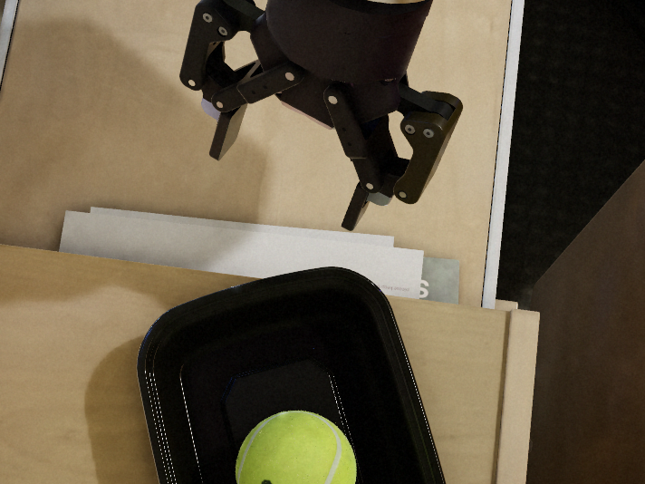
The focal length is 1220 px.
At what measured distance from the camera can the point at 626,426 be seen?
34.85 inches

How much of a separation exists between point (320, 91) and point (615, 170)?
39.26 inches

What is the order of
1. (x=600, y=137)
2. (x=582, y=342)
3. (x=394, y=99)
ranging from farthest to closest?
(x=600, y=137) → (x=582, y=342) → (x=394, y=99)

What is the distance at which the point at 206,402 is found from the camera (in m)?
0.73

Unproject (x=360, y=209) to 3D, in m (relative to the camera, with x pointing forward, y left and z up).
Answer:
(0.662, -0.020, 0.017)

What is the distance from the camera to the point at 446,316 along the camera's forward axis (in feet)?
2.44

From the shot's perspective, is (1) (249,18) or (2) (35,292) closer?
(1) (249,18)

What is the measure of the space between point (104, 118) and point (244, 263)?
0.451 feet

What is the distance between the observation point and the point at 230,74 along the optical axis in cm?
65.6

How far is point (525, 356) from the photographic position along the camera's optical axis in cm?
73.4

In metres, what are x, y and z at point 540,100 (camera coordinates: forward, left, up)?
(1.564, -0.279, 0.181)

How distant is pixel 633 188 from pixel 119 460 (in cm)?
48.3

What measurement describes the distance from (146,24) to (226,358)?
0.797 ft

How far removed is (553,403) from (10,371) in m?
0.61

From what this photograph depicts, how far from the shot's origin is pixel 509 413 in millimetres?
725

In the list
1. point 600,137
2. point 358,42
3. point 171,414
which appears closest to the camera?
point 358,42

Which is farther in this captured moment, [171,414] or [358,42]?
[171,414]

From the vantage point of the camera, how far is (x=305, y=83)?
0.62m

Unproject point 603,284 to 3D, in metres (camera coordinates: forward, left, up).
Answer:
(1.037, -0.239, -0.036)

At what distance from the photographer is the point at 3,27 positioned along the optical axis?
82.4cm

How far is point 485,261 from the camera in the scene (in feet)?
2.59
